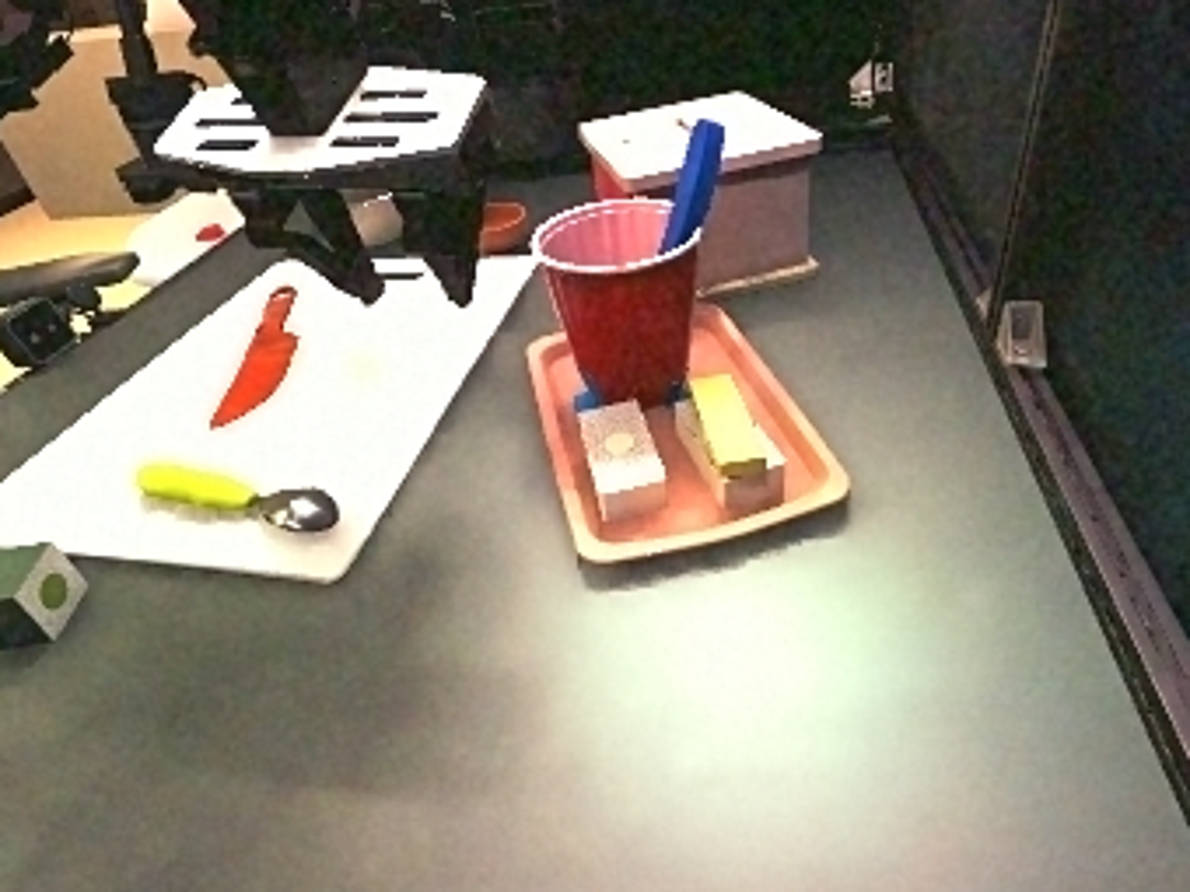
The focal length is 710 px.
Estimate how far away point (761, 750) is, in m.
0.273
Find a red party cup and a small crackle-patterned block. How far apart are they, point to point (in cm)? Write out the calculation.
Red party cup: at (624, 320), depth ≈ 39.1 cm
Small crackle-patterned block: at (617, 432), depth ≈ 40.2 cm
Offset in the image plane ≈ 6.3 cm
Depth offset = 40.2 − 39.1 = 1.1 cm
Total distance = √(offset in the image plane² + depth offset²) = √(6.3² + 1.1²) = 6.4 cm
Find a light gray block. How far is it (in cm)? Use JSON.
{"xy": [729, 487], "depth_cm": 36.3}
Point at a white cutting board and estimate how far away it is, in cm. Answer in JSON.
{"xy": [75, 498], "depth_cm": 44.0}
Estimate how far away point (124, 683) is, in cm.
33.3
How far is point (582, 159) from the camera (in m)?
0.824
